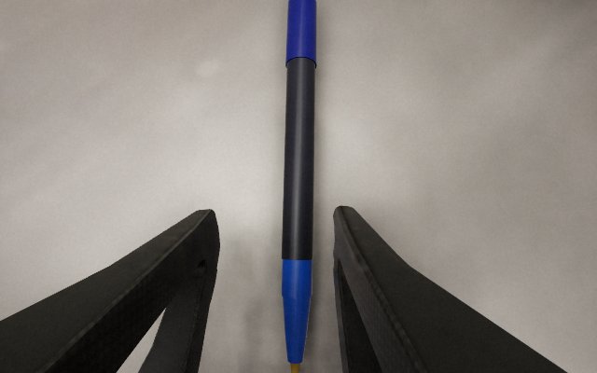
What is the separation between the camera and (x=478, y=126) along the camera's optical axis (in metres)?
0.113

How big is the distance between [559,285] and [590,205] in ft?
0.102

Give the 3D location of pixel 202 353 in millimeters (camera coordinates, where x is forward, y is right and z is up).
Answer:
(102, -32, -56)

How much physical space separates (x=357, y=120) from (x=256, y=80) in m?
0.042

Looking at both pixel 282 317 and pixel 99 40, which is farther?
pixel 99 40

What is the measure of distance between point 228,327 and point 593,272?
12.6cm

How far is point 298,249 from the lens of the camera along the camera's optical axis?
3.75 inches

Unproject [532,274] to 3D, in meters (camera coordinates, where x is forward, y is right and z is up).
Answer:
(0.103, 0.080, -0.030)

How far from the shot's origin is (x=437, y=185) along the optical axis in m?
0.109

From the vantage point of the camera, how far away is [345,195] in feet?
0.359

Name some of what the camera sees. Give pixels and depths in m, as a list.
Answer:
- blue pen (303,33): 0.108 m

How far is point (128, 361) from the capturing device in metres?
0.102

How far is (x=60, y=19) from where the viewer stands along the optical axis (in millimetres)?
126

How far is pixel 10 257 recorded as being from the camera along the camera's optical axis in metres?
0.109

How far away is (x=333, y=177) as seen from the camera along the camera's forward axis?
0.364ft

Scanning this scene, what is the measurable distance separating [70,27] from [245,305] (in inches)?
5.24
